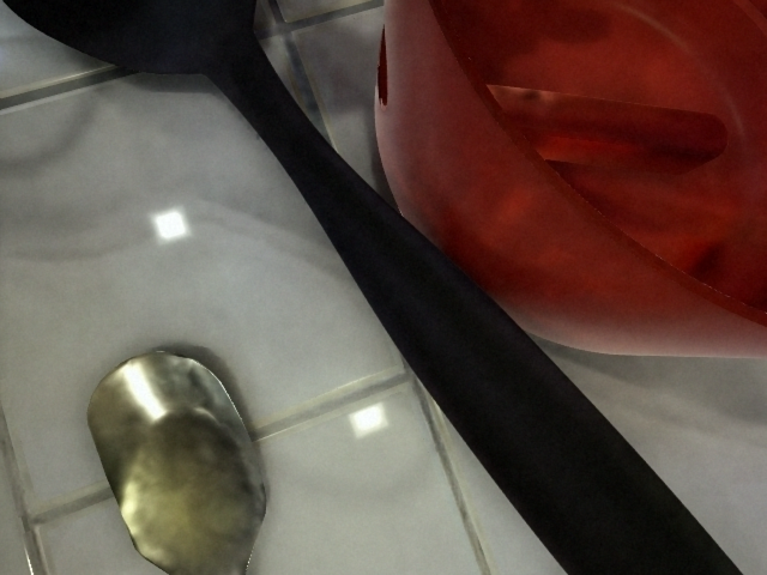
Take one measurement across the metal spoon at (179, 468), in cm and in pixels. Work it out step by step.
True size ≈ 3.5 cm
Endpoints: (113, 495), (251, 440)
Size in pixels = √((251 - 113)² + (495 - 440)²) = 149 px
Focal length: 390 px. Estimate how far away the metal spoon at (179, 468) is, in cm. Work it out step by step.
Distance = focal length · true size / size in pixels = 390 · 3.5 / 149 = 9.2 cm
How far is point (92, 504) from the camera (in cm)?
10.1
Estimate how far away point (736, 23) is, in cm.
11.5
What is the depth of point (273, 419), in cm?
10.6
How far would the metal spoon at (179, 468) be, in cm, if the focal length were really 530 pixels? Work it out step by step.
Distance = focal length · true size / size in pixels = 530 · 3.5 / 149 = 12.4 cm
